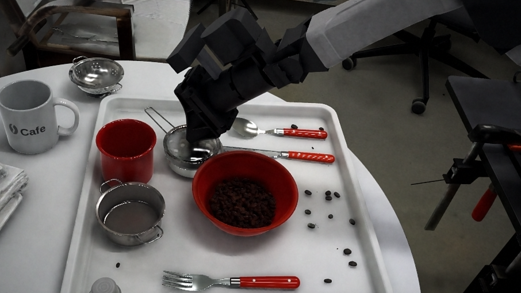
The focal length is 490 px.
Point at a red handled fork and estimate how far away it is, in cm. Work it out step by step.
Position in the image: (290, 284)
Edge pixels: (162, 280), (298, 286)
Size in pixels = √((298 - 162)² + (286 - 280)²) = 136 px
True size ≈ 19.0 cm
Depth = focal length · true size / size in pixels = 490 · 19.0 / 136 = 68.5 cm
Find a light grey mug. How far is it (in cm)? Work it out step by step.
Position in the image: (27, 102)
Edge pixels: (30, 79), (50, 147)
Size in pixels = √((50 - 30)² + (147 - 79)²) = 71 px
True size ≈ 11.8 cm
Depth = focal length · true size / size in pixels = 490 · 11.8 / 71 = 81.4 cm
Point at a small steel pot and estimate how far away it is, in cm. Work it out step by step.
Position in the image: (144, 212)
Edge pixels: (95, 210), (162, 216)
Size in pixels = √((162 - 95)² + (216 - 210)²) = 67 px
True size ≈ 9.5 cm
Depth = focal length · true size / size in pixels = 490 · 9.5 / 67 = 69.5 cm
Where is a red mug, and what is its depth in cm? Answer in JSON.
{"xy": [130, 149], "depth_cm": 83.0}
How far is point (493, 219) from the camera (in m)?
1.838
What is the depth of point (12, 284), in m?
0.650
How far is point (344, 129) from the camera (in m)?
2.110
